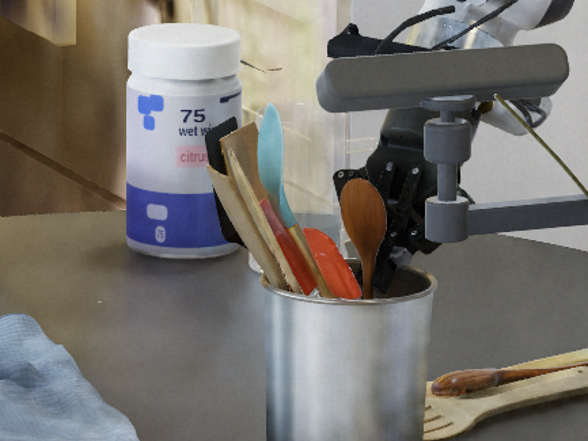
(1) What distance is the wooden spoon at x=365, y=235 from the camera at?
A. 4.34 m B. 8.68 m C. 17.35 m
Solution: A. 4.34 m
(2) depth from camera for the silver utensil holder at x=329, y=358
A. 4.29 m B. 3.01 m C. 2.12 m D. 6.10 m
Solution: A. 4.29 m
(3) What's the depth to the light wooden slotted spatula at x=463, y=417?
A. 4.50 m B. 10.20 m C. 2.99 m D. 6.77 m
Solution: A. 4.50 m
